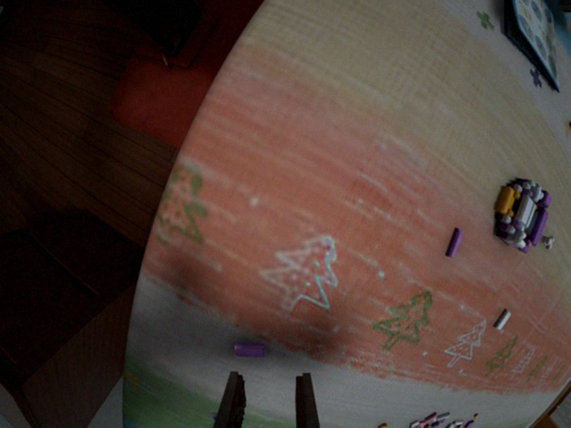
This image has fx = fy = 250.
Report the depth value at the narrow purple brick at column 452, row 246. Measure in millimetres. I'd estimate 111 millimetres.
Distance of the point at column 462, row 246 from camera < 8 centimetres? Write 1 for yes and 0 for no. 0
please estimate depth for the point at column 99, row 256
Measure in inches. Around 26.3 inches.
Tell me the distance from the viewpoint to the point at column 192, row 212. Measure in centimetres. The point at column 192, row 212 sits about 11.1 centimetres away.
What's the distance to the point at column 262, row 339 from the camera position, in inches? About 4.9 inches.
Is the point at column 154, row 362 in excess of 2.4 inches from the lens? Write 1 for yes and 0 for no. 1
